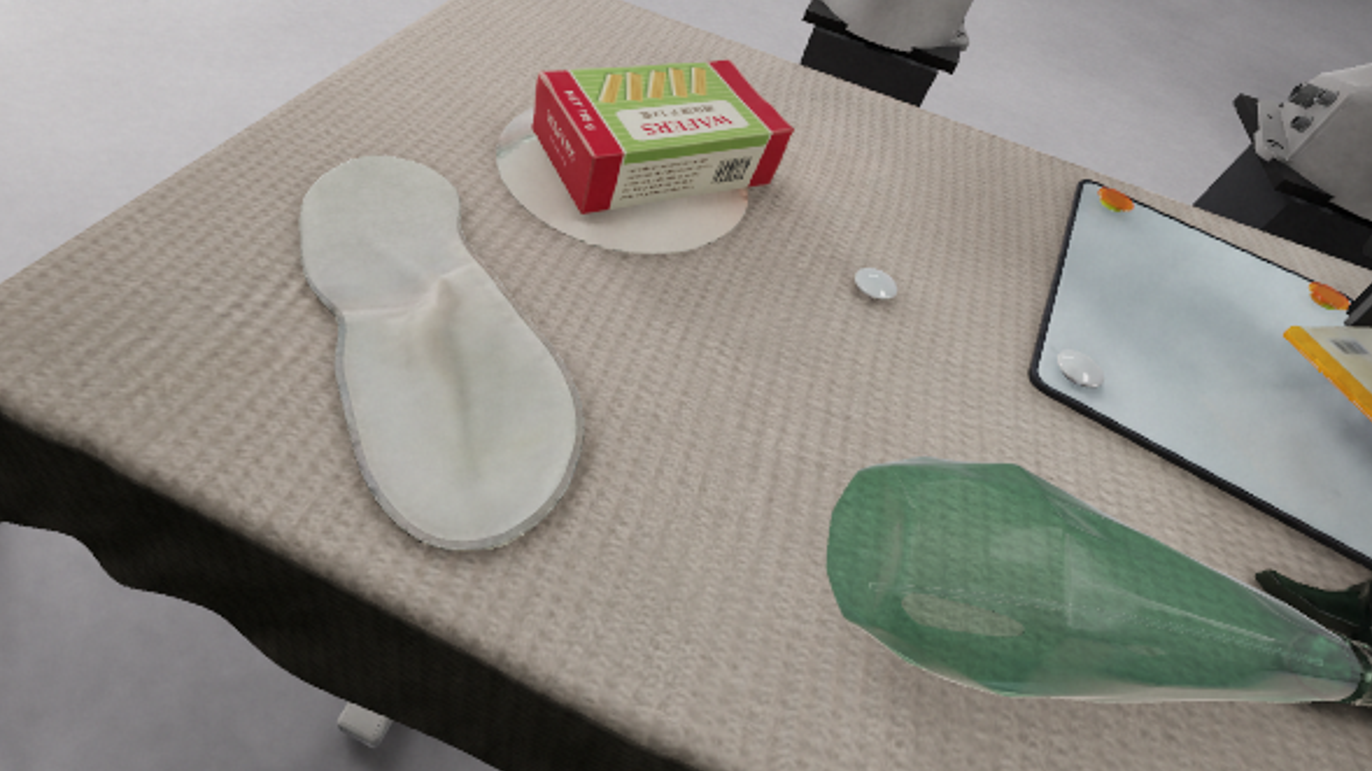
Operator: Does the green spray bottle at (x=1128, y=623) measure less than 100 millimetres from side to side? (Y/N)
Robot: Y
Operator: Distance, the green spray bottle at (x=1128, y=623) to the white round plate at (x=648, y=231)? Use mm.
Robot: Roughly 322 millimetres in a straight line.
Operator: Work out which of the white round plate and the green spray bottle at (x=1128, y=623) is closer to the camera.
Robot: Looks like the green spray bottle.
